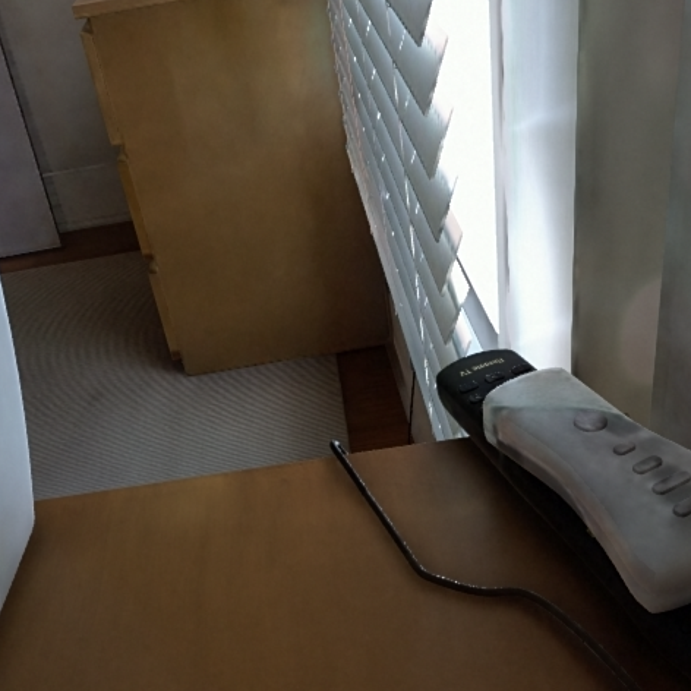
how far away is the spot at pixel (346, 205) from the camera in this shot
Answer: 1.73 m
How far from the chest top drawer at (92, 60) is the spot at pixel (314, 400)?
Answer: 0.74 m
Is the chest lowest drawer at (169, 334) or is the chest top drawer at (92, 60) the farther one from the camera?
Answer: the chest lowest drawer
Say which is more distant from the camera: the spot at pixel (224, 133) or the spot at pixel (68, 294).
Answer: the spot at pixel (68, 294)
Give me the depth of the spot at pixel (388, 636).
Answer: 0.37 m
